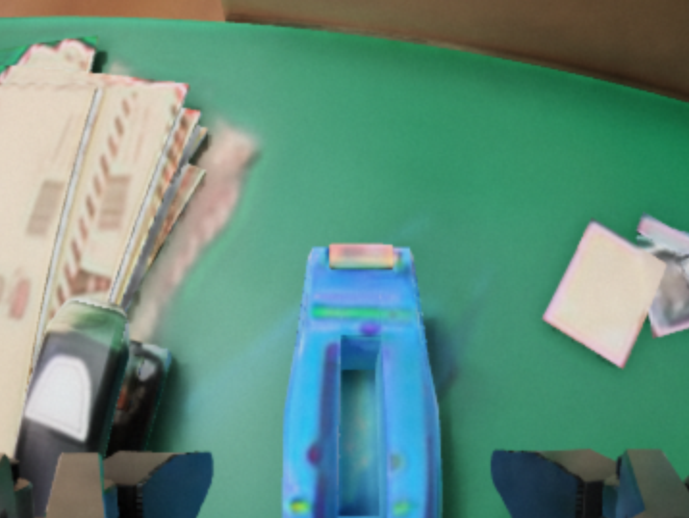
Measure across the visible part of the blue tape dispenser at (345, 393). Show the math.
Physical size ≈ 4.5 cm
Opposite edges: (286, 393), (434, 393)
Size in the image = 434 - 286 = 148 px
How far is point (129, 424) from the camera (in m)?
0.223
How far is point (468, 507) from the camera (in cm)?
22.2
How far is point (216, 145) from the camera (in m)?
0.272
